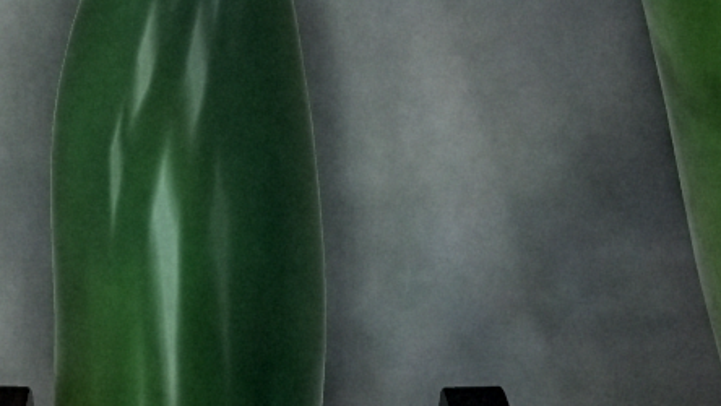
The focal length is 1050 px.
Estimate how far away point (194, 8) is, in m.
0.091
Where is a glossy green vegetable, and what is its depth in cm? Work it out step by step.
Pixel: (239, 356)
Endpoints: (52, 266), (324, 261)
Span in pixels = √((324 − 52)² + (266 − 261)²) = 272 px
Actual span ≈ 2.9 cm
Distance = focal length × actual span ÷ span in pixels = 1050 × 2.9 ÷ 272 = 11.2 cm
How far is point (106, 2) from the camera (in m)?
0.093
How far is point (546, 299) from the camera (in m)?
0.133
